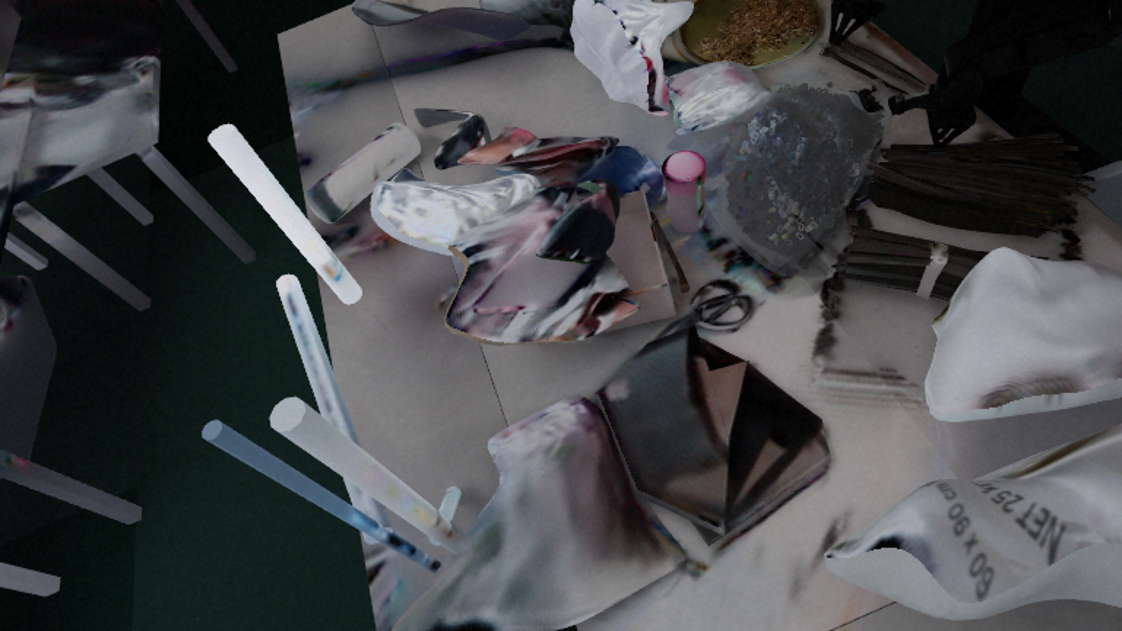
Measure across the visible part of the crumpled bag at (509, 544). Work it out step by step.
Real size ≈ 36.9 cm
Edges: (413, 600), (628, 477)
Size in pixels = √((628 - 413)² + (600 - 477)²) = 248 px
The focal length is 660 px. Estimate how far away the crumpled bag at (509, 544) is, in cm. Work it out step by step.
Distance from the camera = focal length · real size / size in pixels = 660 · 36.9 / 248 = 98.2 cm
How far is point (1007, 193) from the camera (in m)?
1.15
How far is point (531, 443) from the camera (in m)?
1.08
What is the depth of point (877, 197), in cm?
124.4
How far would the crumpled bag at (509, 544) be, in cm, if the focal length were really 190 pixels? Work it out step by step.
Distance from the camera = focal length · real size / size in pixels = 190 · 36.9 / 248 = 28.3 cm
